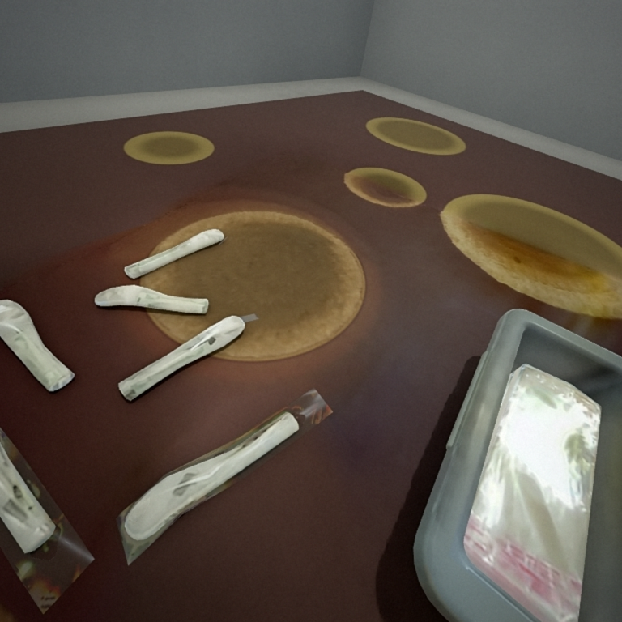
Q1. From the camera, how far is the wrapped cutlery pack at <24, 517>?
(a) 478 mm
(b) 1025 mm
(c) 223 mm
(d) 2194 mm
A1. (c)

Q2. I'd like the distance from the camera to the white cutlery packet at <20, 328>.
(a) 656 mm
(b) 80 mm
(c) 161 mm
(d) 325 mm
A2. (d)

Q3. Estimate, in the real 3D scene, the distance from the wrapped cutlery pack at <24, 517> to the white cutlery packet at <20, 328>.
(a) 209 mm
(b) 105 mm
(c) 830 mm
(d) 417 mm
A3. (a)

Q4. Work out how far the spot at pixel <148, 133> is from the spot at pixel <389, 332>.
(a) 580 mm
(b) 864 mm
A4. (b)

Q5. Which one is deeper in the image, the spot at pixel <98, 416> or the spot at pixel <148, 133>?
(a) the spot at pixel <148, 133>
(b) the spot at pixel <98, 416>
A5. (a)

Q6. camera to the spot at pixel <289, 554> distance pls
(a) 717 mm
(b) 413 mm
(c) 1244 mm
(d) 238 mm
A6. (d)

